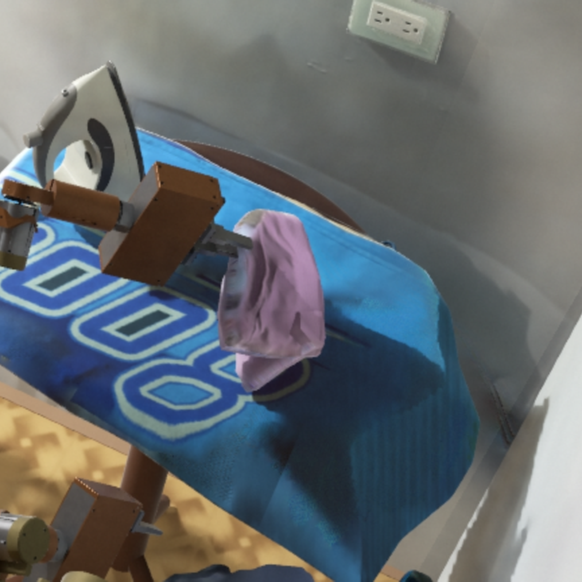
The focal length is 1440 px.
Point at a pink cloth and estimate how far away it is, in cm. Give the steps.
Position in the image: (288, 321)
Edges: (266, 210), (273, 378)
Size in pixels = sqrt((273 - 266)**2 + (378 - 210)**2) = 168 px
Physical size ~ 21.3 cm
Depth = focal length * physical size / size in pixels = 1440 * 21.3 / 168 = 182.6 cm
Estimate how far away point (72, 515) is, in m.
1.633
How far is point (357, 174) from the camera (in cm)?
216.7
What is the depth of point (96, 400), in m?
1.804
